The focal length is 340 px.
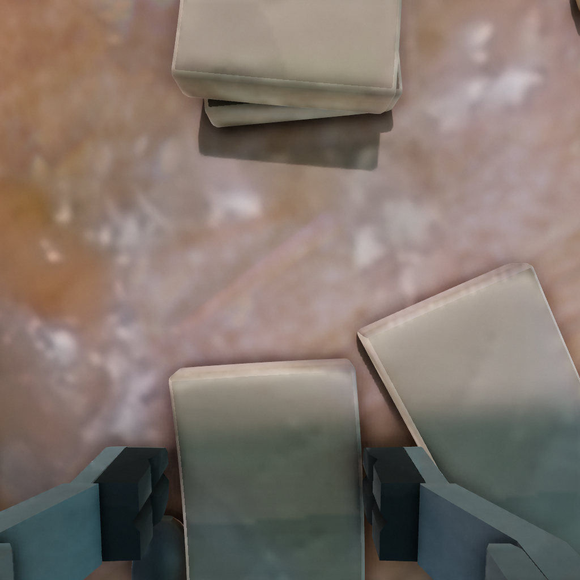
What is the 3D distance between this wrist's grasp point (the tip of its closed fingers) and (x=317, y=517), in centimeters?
2.0

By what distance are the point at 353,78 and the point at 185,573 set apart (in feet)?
0.467

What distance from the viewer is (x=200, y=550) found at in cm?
9.3

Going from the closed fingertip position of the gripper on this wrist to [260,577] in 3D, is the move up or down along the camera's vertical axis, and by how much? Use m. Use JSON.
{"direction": "down", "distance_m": 0.031}

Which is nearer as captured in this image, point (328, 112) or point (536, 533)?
point (536, 533)

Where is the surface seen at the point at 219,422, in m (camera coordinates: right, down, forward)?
(-0.019, 0.035, 0.091)

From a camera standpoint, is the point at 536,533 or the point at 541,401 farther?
the point at 541,401

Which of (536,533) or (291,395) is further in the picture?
(291,395)

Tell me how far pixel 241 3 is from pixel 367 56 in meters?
0.030

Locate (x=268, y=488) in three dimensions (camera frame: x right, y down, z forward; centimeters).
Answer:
(-0.6, 5.4, 9.2)

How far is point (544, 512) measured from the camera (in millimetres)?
92

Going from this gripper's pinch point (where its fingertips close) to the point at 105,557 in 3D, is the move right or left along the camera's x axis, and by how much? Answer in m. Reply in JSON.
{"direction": "left", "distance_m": 0.033}

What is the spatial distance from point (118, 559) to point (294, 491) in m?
0.043

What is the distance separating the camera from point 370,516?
0.083 metres

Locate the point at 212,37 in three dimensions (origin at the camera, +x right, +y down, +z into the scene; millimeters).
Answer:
(-17, -56, 75)

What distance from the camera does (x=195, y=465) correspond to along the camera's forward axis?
0.092m

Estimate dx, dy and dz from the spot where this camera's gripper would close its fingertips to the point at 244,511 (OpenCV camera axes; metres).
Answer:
(-0.006, 0.012, 0.001)

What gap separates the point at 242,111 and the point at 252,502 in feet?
0.341

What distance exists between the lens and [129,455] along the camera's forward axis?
0.082 m

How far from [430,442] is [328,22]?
0.345 feet

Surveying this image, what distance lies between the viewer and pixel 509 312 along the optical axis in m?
0.089

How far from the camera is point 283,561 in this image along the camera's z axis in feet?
0.305

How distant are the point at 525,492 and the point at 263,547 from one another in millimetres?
73

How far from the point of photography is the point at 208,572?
3.67 inches

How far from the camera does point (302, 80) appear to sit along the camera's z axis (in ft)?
0.248
